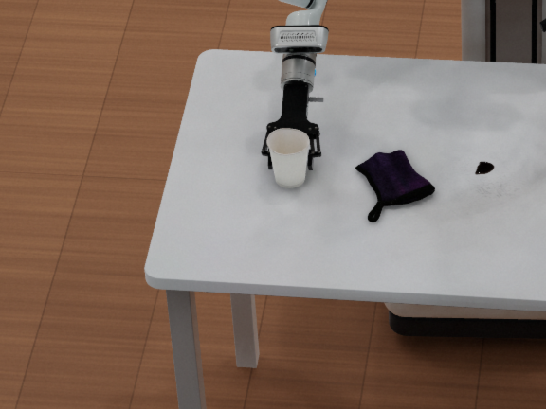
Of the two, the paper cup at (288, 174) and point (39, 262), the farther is point (39, 262).
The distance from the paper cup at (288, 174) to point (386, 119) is 0.24 meters.
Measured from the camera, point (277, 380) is 5.24 meters away.
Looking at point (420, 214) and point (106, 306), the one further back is point (106, 306).
